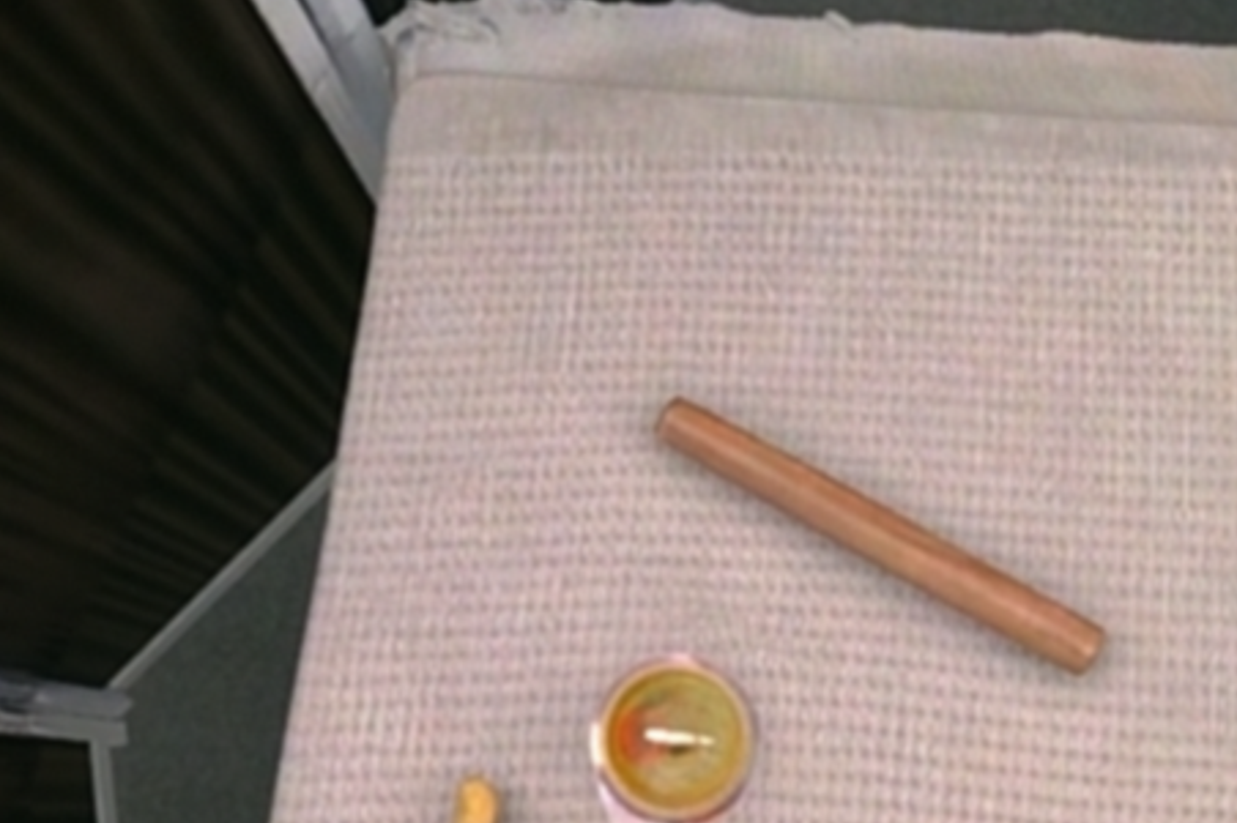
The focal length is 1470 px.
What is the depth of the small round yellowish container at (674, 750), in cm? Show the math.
Physical size ≈ 8.4 cm
Opposite edges: (593, 769), (757, 715)
Apparent size = √((757 - 593)² + (769 - 715)²) = 173 px
Distance = focal length × physical size / apparent size = 1470 × 8.4 / 173 = 71.4 cm
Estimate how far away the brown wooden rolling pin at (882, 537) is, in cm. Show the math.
Physical size ≈ 23.9 cm
Opposite edges: (662, 415), (1096, 656)
Apparent size = √((1096 - 662)² + (656 - 415)²) = 496 px
Distance = focal length × physical size / apparent size = 1470 × 23.9 / 496 = 70.8 cm
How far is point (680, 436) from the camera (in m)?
0.74
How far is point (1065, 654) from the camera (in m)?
0.70
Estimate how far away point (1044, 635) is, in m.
0.70
